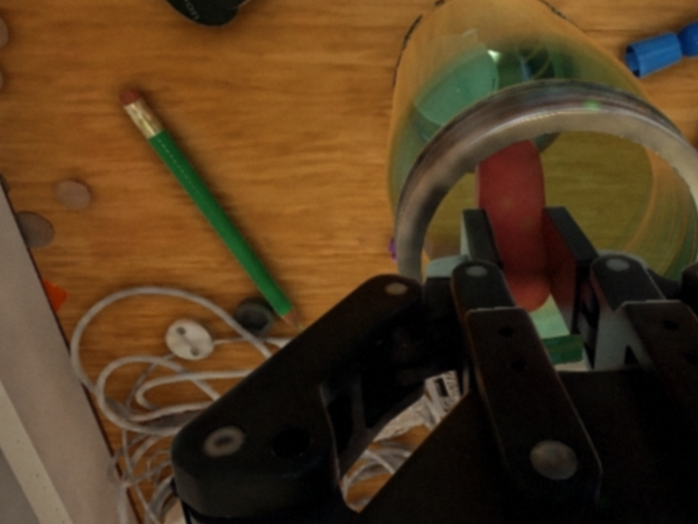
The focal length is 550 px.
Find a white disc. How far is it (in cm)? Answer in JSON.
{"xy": [196, 343], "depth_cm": 36.3}
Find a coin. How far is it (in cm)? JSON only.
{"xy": [67, 197], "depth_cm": 31.5}
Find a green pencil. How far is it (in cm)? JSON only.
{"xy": [247, 262], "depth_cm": 33.0}
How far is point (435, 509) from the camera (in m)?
0.071
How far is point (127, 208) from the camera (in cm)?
32.2
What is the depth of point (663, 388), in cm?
8.4
